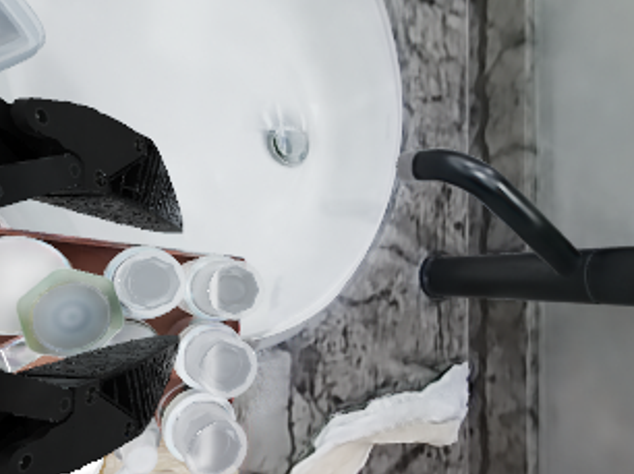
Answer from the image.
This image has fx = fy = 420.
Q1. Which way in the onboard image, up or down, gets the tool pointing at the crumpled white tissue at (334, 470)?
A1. Down

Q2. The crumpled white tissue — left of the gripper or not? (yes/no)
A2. No

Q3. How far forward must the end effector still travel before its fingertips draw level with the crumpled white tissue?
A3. Around 0.167 meters

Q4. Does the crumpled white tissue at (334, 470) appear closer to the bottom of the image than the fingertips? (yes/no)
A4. Yes

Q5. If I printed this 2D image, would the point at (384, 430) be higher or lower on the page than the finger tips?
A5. Lower

